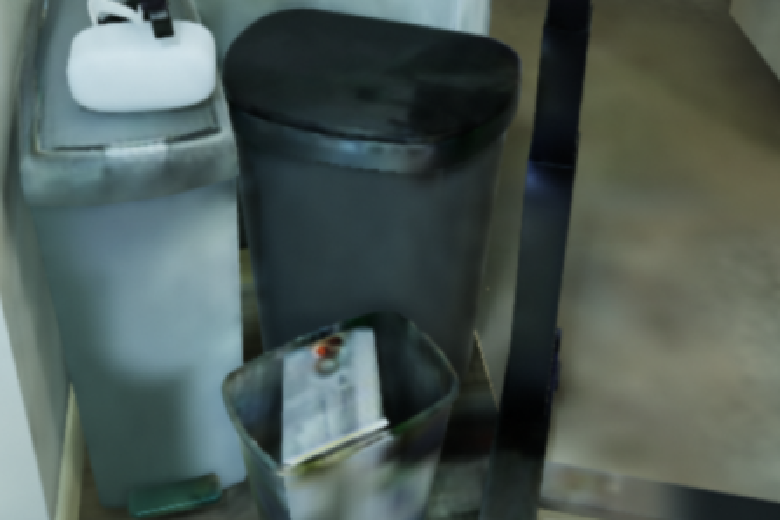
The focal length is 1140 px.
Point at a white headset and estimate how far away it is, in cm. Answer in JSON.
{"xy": [136, 75], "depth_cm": 126.8}
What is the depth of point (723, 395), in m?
1.77
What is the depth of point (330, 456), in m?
1.33
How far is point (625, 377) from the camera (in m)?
1.79
